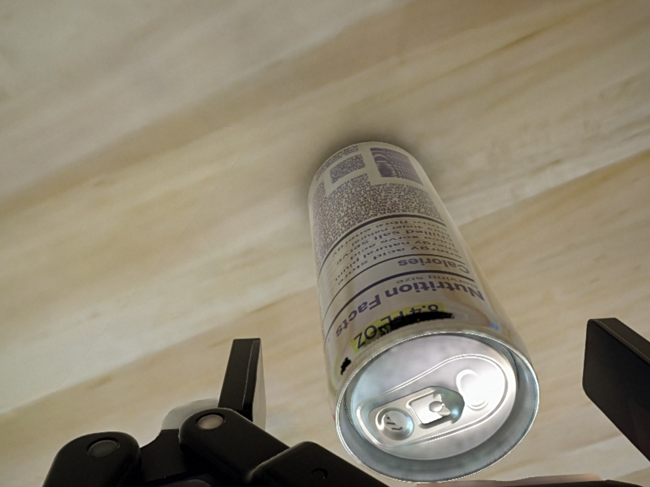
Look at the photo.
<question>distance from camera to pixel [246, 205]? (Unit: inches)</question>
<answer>10.5 inches</answer>
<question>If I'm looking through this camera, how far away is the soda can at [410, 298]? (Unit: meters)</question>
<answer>0.147 meters</answer>
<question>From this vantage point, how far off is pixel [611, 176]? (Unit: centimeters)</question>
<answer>27.2 centimeters</answer>
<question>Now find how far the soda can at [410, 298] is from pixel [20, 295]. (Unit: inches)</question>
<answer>8.4 inches</answer>
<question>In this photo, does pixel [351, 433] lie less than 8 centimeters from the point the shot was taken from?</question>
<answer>no</answer>
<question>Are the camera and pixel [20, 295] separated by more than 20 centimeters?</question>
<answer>yes</answer>
